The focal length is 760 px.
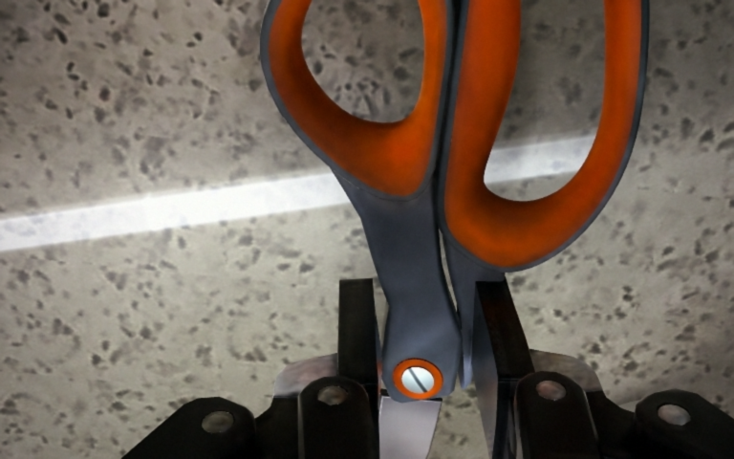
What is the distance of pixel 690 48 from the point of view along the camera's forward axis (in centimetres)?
19.0

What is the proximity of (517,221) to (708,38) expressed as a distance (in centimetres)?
7.7

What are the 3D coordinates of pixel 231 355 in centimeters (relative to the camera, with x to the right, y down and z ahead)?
(-4.1, 3.8, 22.8)

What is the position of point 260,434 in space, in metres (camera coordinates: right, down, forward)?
(-0.018, 0.034, 0.126)

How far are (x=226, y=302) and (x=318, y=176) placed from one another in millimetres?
48

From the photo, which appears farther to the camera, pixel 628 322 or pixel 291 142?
pixel 628 322

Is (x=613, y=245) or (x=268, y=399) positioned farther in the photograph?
(x=268, y=399)

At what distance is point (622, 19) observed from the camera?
0.455 feet

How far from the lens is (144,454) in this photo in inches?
4.48

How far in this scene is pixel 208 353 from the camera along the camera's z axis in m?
0.23

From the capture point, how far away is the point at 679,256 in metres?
0.22

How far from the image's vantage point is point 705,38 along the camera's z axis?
18.9cm

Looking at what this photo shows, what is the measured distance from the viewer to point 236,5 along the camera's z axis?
185mm

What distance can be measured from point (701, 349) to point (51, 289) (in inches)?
7.60

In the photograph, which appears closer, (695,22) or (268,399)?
(695,22)

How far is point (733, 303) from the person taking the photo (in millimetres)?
223

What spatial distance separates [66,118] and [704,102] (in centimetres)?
16.5
